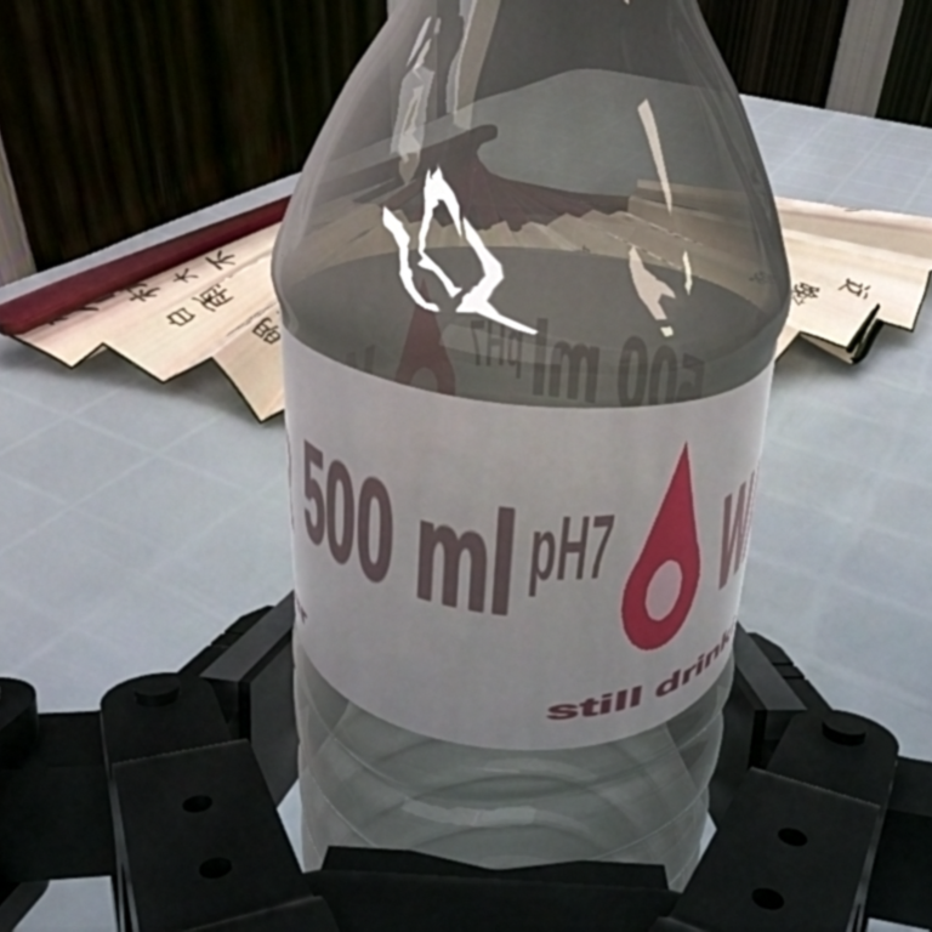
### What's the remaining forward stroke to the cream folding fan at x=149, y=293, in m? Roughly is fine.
Projected onto the approach axis, the distance from the fingertips to the cream folding fan at x=149, y=293 comes to 0.30 metres.

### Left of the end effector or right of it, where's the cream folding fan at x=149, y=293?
The cream folding fan at x=149, y=293 lies to the gripper's left.

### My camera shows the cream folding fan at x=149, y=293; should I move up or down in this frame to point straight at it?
For the jaws to point directly at the cream folding fan at x=149, y=293, the camera frame direction is up.

